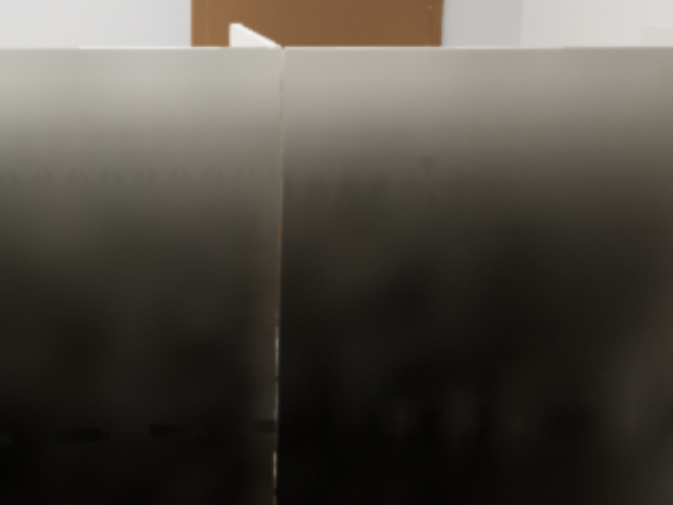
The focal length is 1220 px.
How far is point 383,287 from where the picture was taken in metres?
2.016

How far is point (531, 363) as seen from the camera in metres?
2.105

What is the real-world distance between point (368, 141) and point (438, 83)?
0.141 metres

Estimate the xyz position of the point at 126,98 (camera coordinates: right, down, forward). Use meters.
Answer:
(-0.324, -0.238, 1.866)

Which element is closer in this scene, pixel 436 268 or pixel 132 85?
pixel 132 85

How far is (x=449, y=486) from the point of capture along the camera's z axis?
6.999 ft

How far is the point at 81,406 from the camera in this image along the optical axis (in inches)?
77.68

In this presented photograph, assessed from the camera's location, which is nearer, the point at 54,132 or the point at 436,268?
the point at 54,132

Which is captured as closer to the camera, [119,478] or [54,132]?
[54,132]

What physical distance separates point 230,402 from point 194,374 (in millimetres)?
80

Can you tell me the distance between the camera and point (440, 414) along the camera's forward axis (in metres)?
2.095

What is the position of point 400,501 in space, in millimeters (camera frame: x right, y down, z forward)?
(109, 431, 2122)

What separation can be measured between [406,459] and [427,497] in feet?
0.276

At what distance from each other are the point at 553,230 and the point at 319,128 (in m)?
0.431

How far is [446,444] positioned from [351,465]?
169 mm

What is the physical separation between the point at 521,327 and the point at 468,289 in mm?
118

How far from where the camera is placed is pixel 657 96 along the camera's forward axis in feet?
6.657

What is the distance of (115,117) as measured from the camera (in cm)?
186.9

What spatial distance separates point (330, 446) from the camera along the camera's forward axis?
206.9 centimetres

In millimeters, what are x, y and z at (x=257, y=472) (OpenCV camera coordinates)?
(-134, 375, 2074)

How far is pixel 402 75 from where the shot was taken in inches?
76.10
